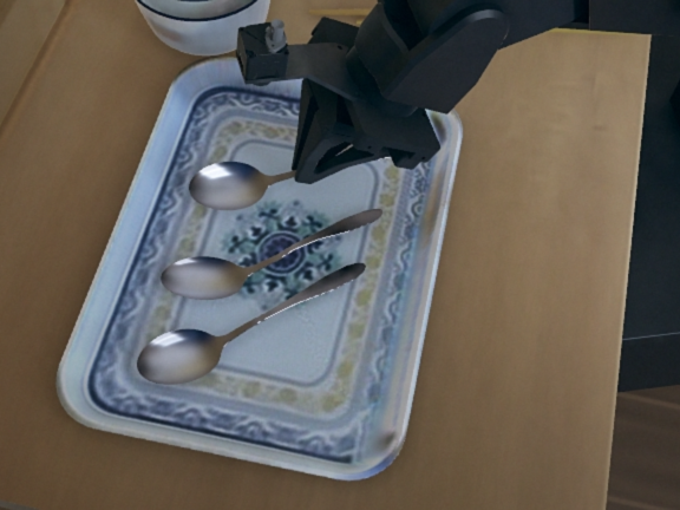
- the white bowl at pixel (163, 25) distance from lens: 697 millimetres
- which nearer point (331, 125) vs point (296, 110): point (331, 125)
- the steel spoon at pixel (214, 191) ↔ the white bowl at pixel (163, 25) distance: 144 millimetres
